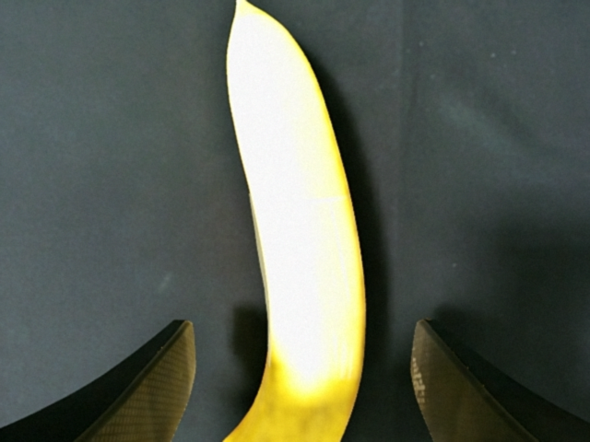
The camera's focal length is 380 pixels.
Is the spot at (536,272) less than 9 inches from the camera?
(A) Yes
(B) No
A
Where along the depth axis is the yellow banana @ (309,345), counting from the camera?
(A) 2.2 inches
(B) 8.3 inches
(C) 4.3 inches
C
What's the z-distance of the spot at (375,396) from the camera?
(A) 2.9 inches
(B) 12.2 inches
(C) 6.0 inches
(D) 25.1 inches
C
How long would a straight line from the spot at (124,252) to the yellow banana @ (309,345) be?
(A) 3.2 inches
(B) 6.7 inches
A
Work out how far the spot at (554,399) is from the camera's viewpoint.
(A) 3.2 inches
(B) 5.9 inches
B
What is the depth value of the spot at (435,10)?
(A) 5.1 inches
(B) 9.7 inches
A
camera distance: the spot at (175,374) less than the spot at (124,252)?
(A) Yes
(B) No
A
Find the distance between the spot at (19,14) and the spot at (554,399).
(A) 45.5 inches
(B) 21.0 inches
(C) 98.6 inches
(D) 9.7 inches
D
